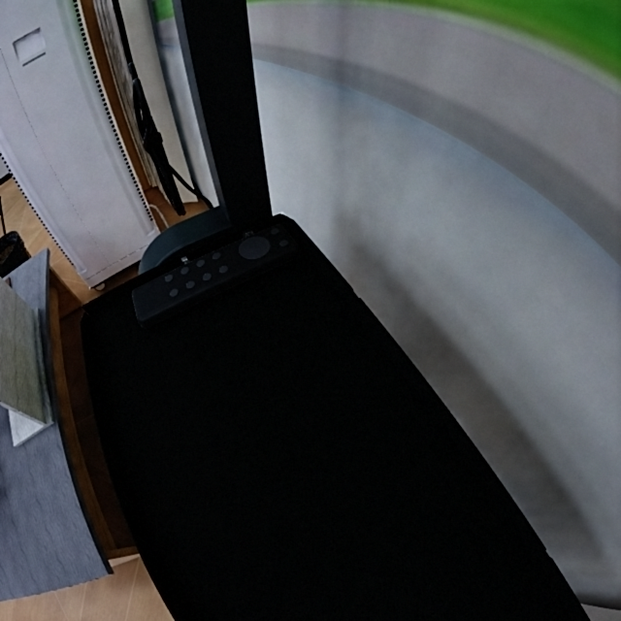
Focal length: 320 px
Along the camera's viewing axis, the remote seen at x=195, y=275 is 24.9 cm out.
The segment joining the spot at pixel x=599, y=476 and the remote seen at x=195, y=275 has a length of 39.0 cm.
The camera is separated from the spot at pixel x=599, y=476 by 16.1 cm.
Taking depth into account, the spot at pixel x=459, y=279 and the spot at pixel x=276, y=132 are 32.0 cm apart.
